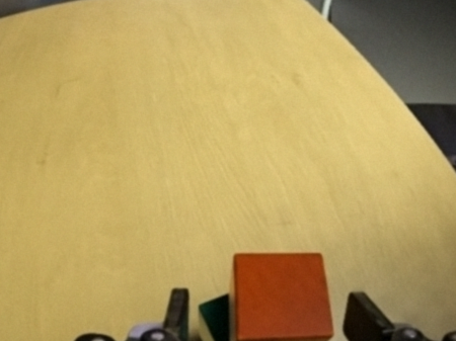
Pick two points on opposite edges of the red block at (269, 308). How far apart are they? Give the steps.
True size ≈ 4.3 cm
Edges: (229, 308), (330, 308)
Apparent size = 330 − 229 = 101 px
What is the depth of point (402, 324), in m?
0.132
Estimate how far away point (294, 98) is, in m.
0.369
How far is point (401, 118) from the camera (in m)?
0.361
